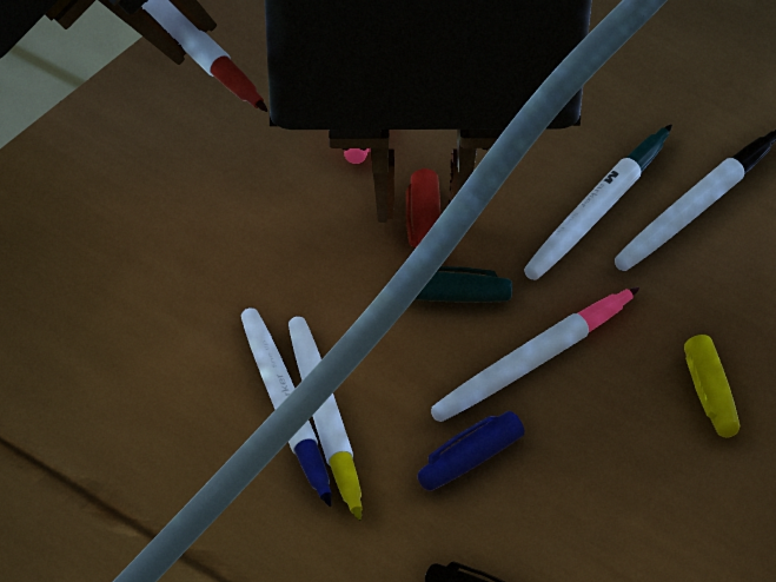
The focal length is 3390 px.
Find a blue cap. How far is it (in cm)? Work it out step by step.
Pixel: (438, 470)
Opposite edges: (458, 433), (477, 465)
Apparent size = √((477 − 458)² + (465 − 433)²) = 37 px
Physical size ≈ 1.6 cm
Depth = focal length × physical size / apparent size = 3390 × 1.6 / 37 = 146.6 cm
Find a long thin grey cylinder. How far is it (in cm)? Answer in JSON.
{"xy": [223, 481], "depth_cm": 86.4}
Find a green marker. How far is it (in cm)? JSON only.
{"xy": [550, 257], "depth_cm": 157.2}
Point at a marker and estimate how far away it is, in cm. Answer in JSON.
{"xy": [534, 358], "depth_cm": 152.8}
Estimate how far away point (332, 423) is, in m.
1.499
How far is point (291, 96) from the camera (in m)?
1.508
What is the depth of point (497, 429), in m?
1.494
